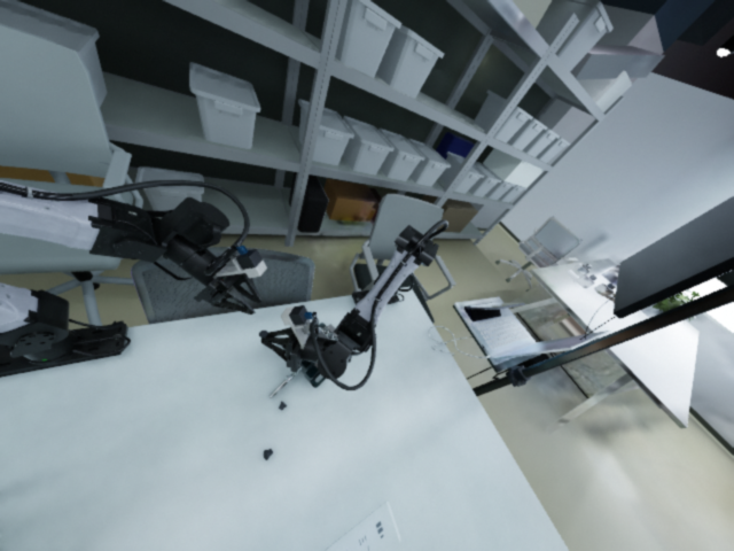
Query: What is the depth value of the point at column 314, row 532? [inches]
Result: 17.5 inches
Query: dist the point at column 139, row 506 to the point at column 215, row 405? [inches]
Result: 6.6 inches
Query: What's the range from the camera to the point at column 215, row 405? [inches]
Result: 19.9 inches
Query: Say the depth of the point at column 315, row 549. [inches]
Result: 17.0 inches
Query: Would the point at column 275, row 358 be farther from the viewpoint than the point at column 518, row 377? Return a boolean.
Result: false
